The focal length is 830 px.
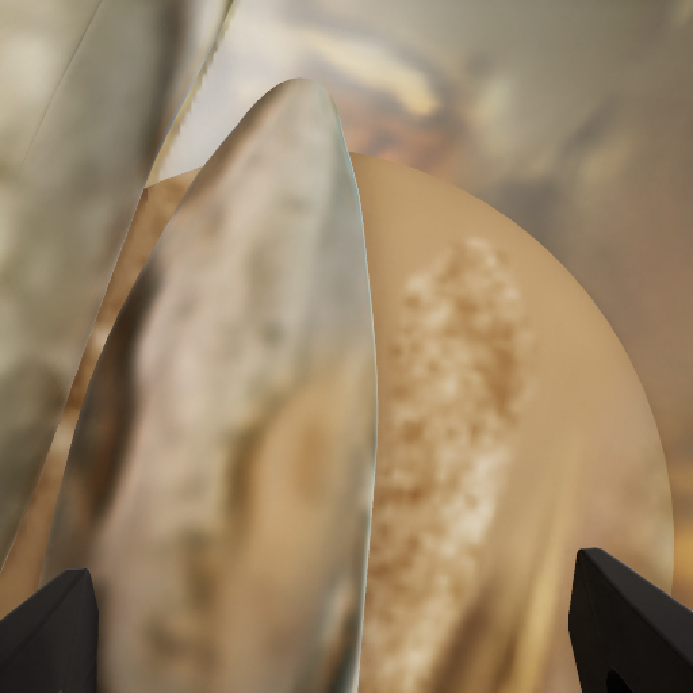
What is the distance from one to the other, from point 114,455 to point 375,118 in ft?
0.21

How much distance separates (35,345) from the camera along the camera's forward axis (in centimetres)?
10.9

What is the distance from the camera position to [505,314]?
13.0 cm

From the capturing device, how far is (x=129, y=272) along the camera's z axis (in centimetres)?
13.0

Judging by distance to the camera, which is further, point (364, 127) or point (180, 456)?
point (364, 127)

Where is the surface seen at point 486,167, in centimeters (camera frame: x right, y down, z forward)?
(2.2, -2.8, 13.1)

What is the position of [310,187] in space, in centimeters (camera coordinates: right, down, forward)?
(-0.5, -2.4, 12.3)

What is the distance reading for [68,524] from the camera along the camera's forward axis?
0.374ft

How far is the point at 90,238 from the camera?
111mm

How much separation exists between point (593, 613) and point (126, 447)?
2.51 inches

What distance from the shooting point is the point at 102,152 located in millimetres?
109

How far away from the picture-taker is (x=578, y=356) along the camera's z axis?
0.425 feet

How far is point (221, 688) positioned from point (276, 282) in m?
0.05

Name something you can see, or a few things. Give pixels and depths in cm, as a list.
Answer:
- grey fish (196, 585): 10.7 cm

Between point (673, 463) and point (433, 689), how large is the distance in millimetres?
50

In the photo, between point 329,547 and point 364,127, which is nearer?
point 329,547

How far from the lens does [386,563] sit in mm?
125
